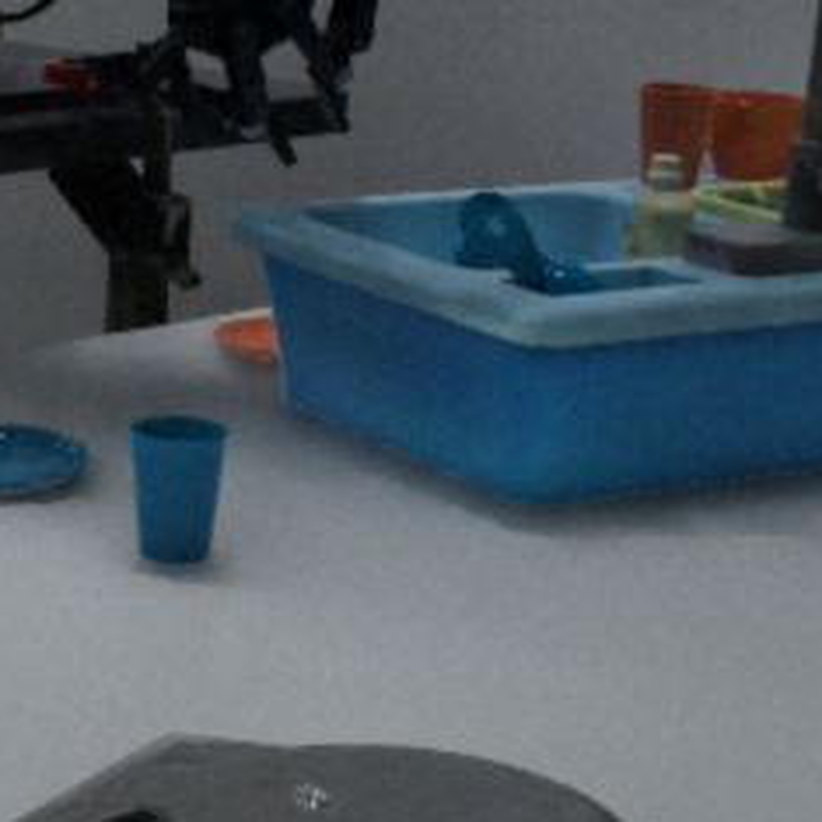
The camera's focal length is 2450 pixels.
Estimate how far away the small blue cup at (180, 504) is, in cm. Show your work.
Real size: about 6.4 cm
Edges: (180, 417), (180, 563)
Apparent size = 563 - 417 = 146 px
Depth = focal length * real size / apparent size = 2450 * 6.4 / 146 = 107.4 cm
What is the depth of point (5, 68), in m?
1.549
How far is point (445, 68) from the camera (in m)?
1.981
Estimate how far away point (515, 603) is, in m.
0.977
